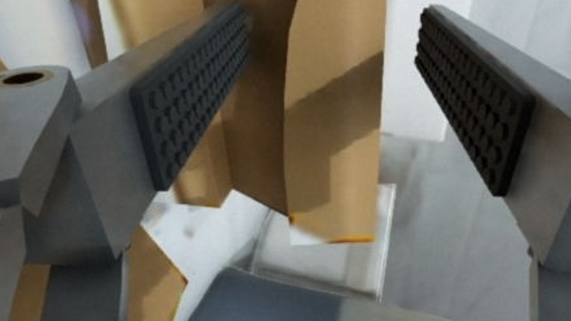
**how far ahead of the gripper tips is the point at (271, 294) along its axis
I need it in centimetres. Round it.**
5 centimetres

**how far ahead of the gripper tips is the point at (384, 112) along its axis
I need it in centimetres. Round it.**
16 centimetres

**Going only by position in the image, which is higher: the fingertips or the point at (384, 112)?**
The fingertips

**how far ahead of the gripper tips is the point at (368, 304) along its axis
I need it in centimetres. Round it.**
4 centimetres

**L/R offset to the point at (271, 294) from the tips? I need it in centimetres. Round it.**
5 centimetres left

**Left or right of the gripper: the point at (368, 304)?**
Right

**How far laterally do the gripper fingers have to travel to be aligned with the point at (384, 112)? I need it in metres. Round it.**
0.04 metres right

